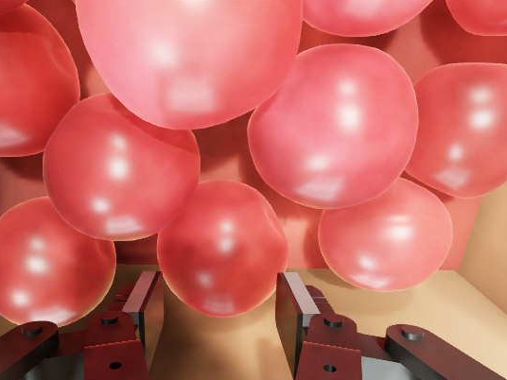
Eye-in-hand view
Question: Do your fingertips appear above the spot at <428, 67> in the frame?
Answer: no

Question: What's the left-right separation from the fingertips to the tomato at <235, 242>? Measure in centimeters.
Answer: right: 0.6 cm

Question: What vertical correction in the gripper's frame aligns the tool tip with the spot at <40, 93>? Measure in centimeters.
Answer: up: 7.5 cm

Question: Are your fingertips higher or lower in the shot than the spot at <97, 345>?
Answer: higher

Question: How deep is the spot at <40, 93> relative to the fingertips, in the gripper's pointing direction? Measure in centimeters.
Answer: 2.2 cm

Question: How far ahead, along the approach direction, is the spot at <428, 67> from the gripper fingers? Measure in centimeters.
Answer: 7.4 cm

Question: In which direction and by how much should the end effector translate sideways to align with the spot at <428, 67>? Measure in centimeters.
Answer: right: 10.0 cm

